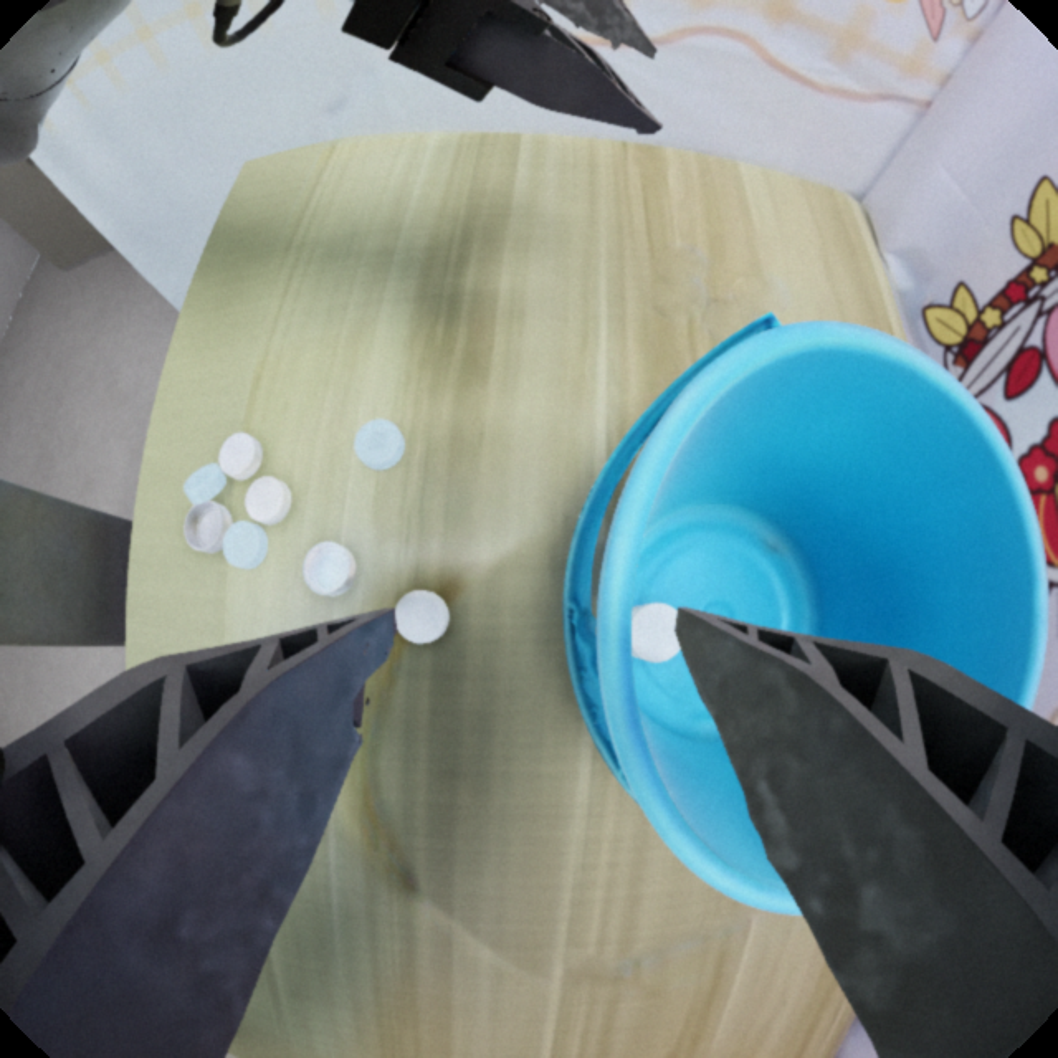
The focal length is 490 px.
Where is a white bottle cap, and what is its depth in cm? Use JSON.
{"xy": [425, 620], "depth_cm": 28.5}
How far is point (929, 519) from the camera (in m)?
0.187
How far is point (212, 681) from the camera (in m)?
0.045
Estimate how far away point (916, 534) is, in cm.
19.9
